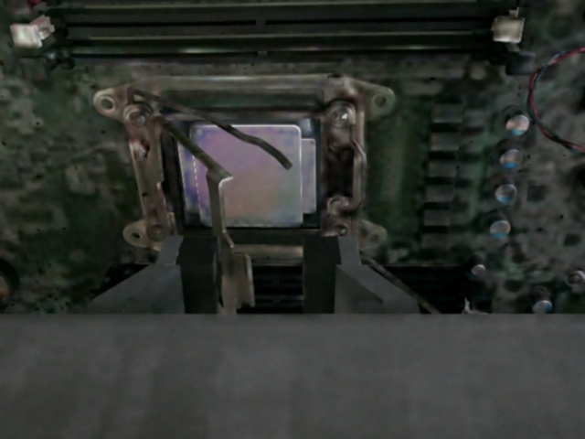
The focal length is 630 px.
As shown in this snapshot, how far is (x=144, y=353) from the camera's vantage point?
114mm

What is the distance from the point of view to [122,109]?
0.219 metres

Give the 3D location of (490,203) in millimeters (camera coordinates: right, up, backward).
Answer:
(74, 6, -234)

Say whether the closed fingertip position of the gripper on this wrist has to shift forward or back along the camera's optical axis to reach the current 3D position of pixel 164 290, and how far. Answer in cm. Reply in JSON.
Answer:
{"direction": "back", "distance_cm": 2.4}

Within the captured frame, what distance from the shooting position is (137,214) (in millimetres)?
246

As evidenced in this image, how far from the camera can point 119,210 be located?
0.806ft

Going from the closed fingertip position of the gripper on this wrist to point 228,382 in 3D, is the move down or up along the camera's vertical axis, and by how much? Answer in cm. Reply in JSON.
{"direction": "down", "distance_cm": 1.8}

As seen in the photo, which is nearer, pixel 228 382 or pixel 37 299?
pixel 228 382

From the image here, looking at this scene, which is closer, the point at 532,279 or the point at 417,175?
the point at 417,175

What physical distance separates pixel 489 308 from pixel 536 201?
0.144ft

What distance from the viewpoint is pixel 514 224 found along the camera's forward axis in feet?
0.784

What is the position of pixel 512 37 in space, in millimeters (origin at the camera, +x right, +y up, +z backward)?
(64, 53, -181)

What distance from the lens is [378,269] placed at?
0.233 meters

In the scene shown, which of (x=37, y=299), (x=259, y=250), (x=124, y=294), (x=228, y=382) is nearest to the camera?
(x=228, y=382)

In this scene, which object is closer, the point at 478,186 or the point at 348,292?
the point at 348,292

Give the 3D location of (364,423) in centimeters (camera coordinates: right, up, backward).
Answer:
(1.1, -3.3, -10.0)

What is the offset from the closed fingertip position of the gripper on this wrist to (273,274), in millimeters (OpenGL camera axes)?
(1, -12, -73)

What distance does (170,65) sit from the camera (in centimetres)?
21.2

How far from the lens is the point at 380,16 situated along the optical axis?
0.631ft

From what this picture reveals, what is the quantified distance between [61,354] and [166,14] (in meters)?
0.120

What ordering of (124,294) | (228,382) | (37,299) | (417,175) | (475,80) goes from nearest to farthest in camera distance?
(228,382) < (124,294) < (475,80) < (417,175) < (37,299)

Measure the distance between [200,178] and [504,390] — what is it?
14.6 centimetres

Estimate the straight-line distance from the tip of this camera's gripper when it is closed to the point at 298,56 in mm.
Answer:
67

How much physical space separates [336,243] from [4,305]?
17.6 centimetres

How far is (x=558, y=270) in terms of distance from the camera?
0.819ft

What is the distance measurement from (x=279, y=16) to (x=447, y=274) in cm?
12.0

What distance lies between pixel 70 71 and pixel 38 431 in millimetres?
148
